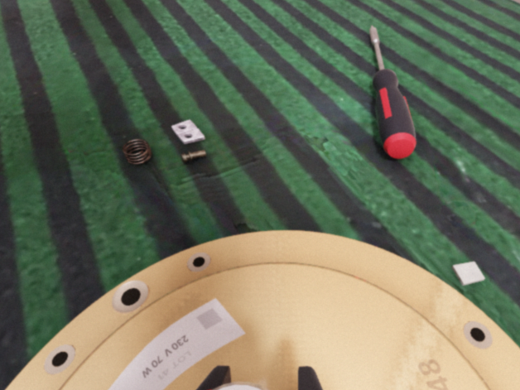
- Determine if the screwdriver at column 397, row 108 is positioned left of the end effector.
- no
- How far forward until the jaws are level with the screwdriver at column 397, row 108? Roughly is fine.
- 0.23 metres
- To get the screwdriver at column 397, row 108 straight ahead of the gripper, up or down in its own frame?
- up
